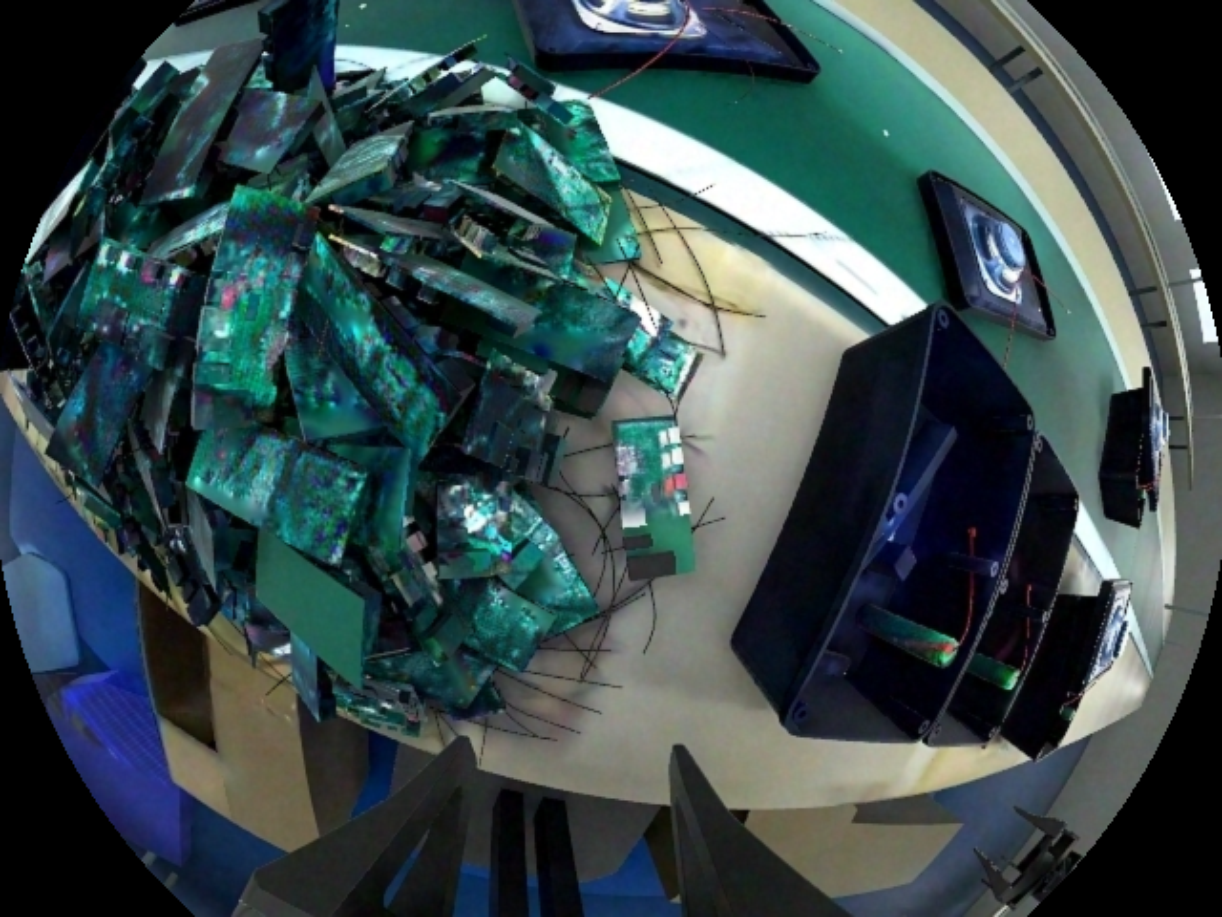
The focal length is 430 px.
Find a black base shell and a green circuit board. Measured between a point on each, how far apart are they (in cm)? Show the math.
Black base shell: at (894, 572), depth: about 21.4 cm
Green circuit board: at (661, 476), depth: about 20.5 cm
Offset across the image: about 16.1 cm
Depth offset = 21.4 - 20.5 = 0.9 cm
Distance = sqrt(offset across the image^2 + depth offset^2) = sqrt(16.1^2 + 0.9^2) = 16.1 cm
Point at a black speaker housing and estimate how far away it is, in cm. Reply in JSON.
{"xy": [970, 272], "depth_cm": 25.9}
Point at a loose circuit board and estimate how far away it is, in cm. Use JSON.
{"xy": [138, 371], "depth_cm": 8.7}
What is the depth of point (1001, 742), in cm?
33.8
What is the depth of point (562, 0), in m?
0.187
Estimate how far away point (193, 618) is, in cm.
12.8
